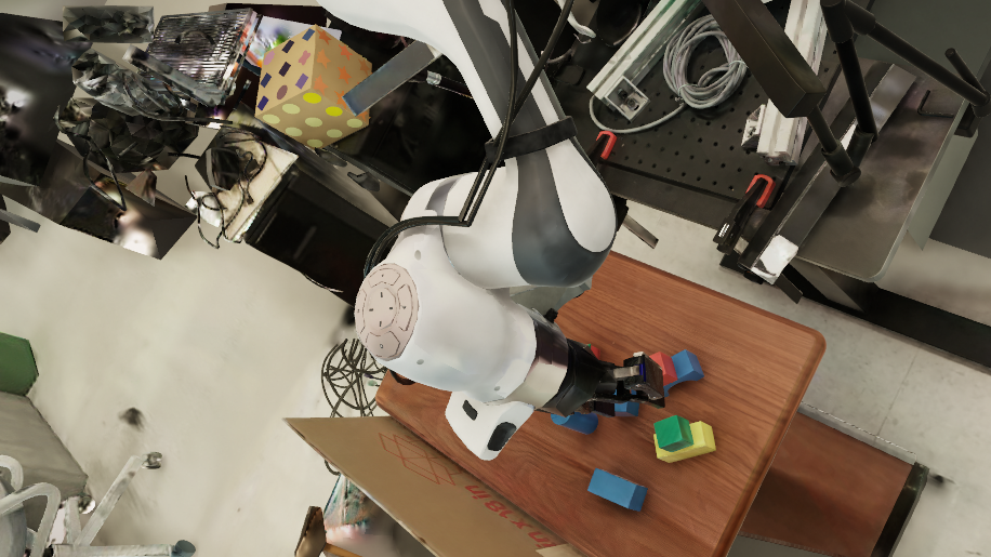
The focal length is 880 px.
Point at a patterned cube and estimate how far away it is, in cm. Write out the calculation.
Location: (315, 71)
Edge pixels: (263, 58), (369, 118)
Span in the image = sqrt((369 - 263)^2 + (118 - 58)^2) = 122 px
Physical span: about 29.9 cm
Distance from the camera = focal length * physical span / span in the image = 880 * 29.9 / 122 = 215.7 cm
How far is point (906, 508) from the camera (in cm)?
150.0
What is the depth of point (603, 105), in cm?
130.9
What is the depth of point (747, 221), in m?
1.08
